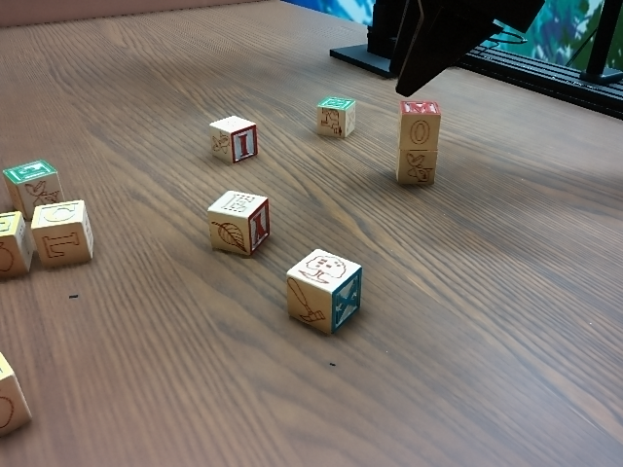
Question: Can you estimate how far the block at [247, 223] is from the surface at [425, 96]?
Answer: 378 mm

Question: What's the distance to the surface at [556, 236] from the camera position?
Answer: 380 mm

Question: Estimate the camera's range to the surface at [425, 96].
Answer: 645 mm

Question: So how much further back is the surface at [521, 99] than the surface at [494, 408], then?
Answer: 380 mm

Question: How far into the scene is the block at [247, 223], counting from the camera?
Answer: 347 mm

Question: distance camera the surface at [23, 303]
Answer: 321 mm

